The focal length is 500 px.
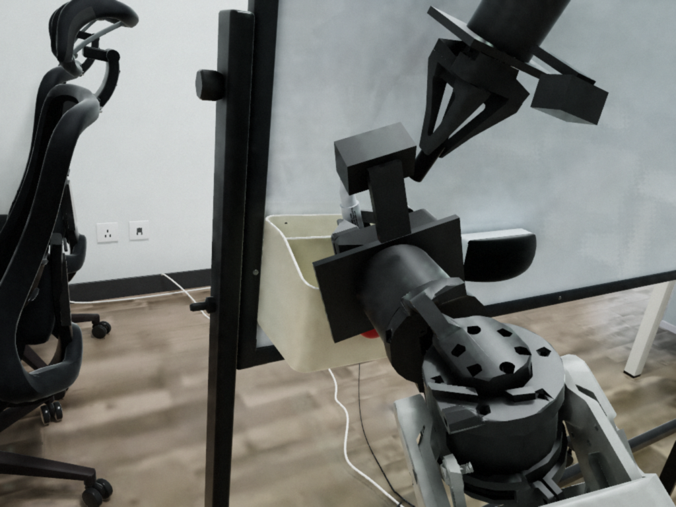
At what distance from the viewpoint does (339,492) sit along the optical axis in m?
1.405

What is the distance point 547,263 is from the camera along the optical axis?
705 mm

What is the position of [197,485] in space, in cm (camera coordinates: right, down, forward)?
(-38.5, 63.4, 137.4)

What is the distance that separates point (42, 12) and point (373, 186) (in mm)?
2019

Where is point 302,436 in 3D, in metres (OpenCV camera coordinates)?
(-0.112, 0.580, 1.598)

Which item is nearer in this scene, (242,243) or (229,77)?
(229,77)

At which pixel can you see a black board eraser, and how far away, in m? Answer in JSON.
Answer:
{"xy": [494, 266], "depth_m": 0.581}

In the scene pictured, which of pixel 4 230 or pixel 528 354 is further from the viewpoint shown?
pixel 4 230

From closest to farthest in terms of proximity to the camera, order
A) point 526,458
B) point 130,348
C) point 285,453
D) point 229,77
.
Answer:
point 526,458 < point 229,77 < point 285,453 < point 130,348

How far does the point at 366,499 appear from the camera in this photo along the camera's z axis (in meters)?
1.394

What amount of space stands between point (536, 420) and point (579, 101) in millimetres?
221

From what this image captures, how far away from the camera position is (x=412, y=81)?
48.5 cm

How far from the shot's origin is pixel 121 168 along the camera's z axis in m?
2.113

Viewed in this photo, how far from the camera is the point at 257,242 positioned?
0.463 m

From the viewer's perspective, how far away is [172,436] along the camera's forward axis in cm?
153.6

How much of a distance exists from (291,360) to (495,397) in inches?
9.35

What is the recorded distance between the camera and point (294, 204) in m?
0.472

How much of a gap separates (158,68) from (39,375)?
4.680 ft
